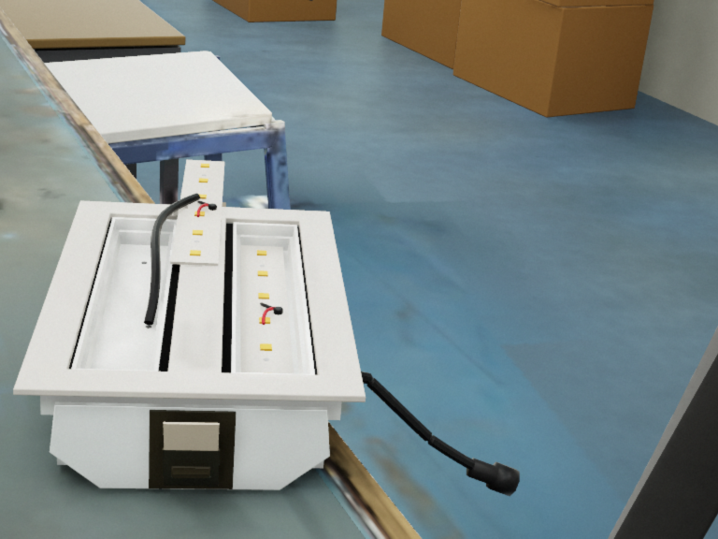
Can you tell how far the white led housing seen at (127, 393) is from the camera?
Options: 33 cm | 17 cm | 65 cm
33 cm
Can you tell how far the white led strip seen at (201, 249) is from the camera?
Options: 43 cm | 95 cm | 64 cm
43 cm
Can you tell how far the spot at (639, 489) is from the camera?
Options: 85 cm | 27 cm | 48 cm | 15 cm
15 cm
